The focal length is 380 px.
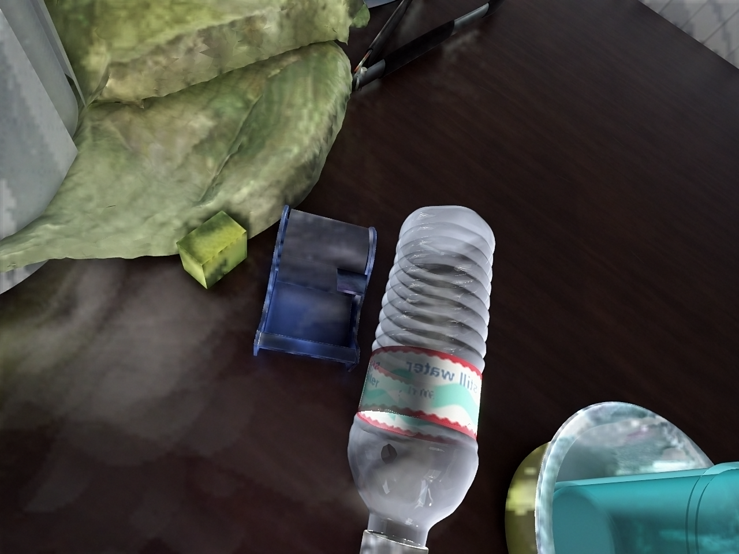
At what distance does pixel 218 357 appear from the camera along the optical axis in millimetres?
218

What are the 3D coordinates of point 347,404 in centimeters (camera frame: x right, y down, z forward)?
(-1.3, 7.5, 22.7)

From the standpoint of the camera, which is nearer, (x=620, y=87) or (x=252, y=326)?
(x=252, y=326)

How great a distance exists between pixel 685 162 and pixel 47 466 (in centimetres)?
62.7

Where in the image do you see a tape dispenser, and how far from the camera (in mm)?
(294, 310), 240 mm

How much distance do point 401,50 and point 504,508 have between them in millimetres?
371

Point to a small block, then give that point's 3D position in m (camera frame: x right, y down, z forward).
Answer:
[229, 243], at (-0.078, -0.019, 0.214)

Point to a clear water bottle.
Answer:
(446, 317)

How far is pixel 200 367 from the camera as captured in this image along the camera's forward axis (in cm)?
21.3

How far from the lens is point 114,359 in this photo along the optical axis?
0.203 meters

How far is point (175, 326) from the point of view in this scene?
0.718 feet

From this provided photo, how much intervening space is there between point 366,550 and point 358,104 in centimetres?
32.1

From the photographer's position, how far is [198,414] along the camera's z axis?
0.668 feet

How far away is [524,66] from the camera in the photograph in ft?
1.455

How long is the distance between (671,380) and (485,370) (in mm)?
165

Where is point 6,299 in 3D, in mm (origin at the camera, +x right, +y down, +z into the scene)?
(-191, 12, 202)

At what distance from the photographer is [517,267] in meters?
0.309

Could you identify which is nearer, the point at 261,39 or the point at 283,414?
the point at 283,414

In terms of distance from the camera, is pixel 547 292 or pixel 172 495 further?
pixel 547 292

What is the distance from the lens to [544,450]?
21.4 centimetres
